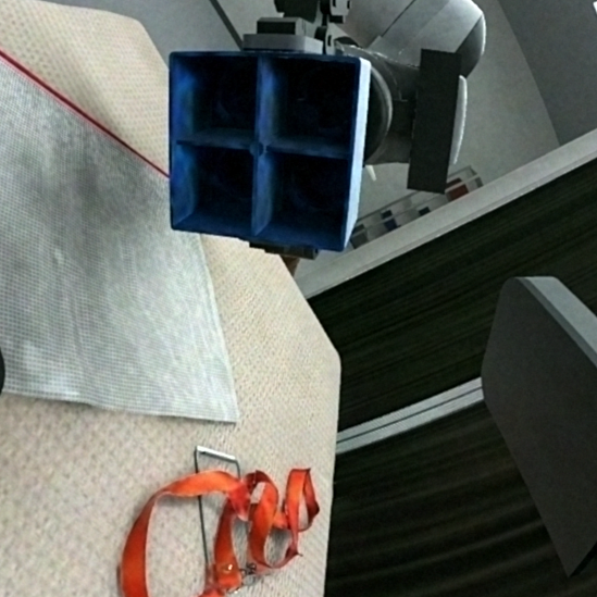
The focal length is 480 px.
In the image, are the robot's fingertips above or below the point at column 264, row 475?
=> above
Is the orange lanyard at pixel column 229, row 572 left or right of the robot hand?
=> left
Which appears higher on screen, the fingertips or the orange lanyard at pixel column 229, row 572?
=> the fingertips
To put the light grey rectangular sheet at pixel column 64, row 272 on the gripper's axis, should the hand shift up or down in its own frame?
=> down
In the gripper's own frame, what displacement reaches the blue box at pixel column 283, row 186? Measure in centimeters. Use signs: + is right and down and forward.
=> 0.9, 1.3, 12.3
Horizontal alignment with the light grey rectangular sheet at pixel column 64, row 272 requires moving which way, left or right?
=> left
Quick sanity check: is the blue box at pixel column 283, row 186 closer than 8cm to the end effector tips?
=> no
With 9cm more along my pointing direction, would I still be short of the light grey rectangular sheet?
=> yes
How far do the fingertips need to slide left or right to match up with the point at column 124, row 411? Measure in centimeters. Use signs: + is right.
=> -8.7
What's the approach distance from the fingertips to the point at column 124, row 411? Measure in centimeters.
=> 15.1
